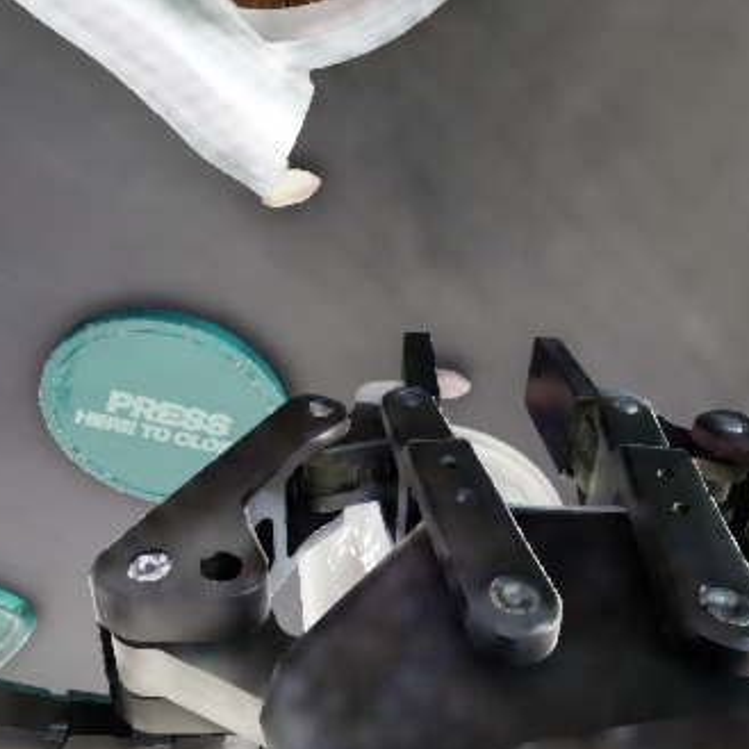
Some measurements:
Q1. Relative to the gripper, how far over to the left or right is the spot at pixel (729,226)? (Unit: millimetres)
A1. Right by 73 millimetres.

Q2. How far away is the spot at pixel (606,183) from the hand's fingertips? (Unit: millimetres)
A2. About 62 millimetres.

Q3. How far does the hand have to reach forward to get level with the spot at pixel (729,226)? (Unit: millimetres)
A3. About 21 millimetres.

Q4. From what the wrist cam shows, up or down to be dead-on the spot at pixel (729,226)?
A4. Up.

